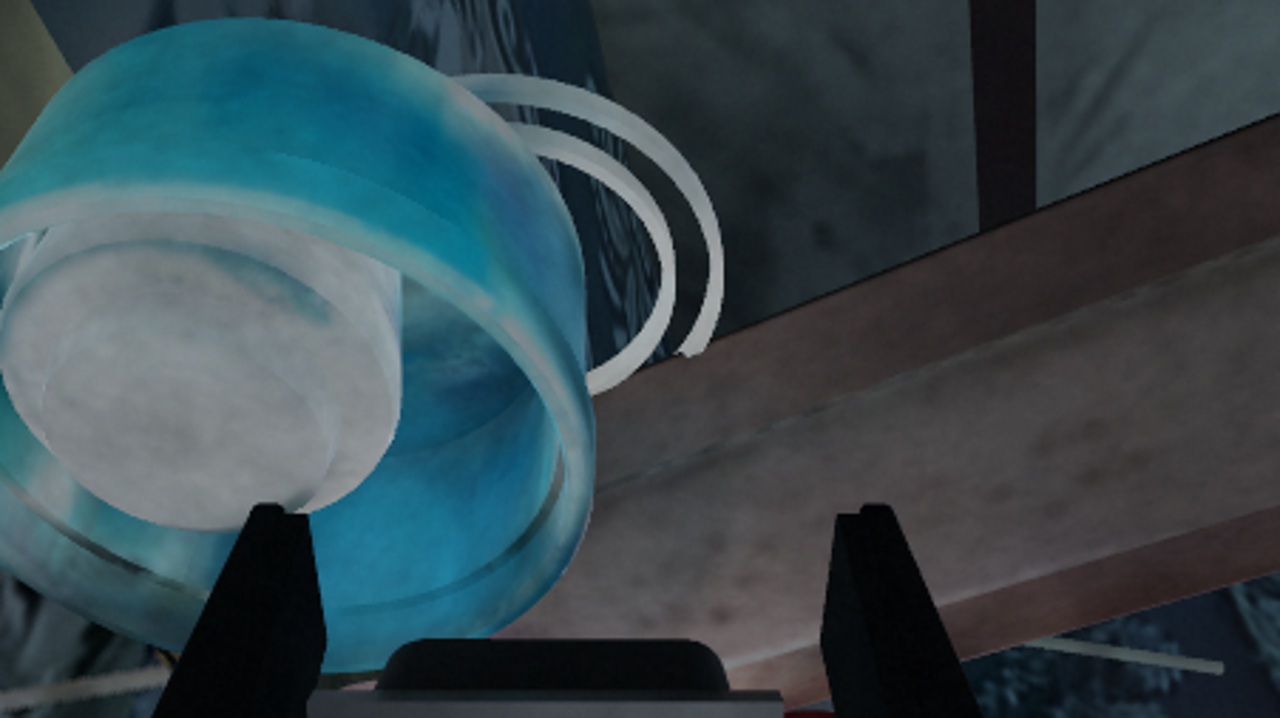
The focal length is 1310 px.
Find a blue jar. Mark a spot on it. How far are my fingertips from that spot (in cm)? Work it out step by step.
Where the fingertips would meet: at (572, 578), depth ≈ 17.4 cm
Blue jar: at (259, 268), depth ≈ 16.9 cm
Forward = object depth - fingertip depth = 16.9 - 17.4 = -0.5 cm
Right of the fingertips ≈ -4.0 cm
Down from the fingertips ≈ -4.0 cm
Distance = sqrt(forward^2 + right^2 + down^2) = sqrt((-0.5)^2 + (-4.0)^2 + (-4.0)^2) = 5.7 cm
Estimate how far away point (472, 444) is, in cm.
23.4
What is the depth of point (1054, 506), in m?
0.217
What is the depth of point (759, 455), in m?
0.211
